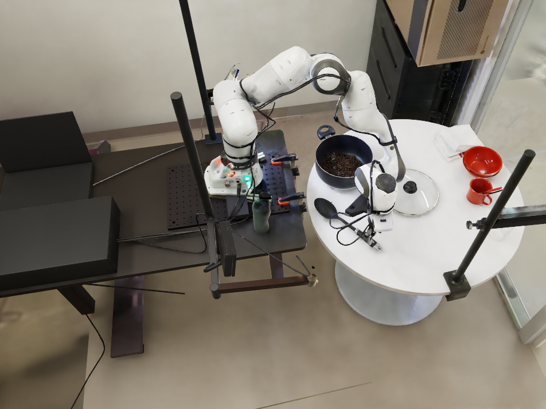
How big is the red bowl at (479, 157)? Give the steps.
Real span ≈ 16.2 cm
Edges: (464, 154), (501, 167)
Span in the image = √((501 − 464)² + (167 − 154)²) = 39 px
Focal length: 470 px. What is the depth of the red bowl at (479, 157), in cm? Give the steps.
Distance from the camera = focal length × real span / span in the image = 470 × 16.2 / 39 = 195.2 cm
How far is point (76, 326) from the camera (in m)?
2.445
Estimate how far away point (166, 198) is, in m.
1.836
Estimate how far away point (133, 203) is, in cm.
182.4
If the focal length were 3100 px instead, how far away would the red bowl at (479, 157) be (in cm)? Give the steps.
Distance from the camera = focal length × real span / span in the image = 3100 × 16.2 / 39 = 1287.7 cm
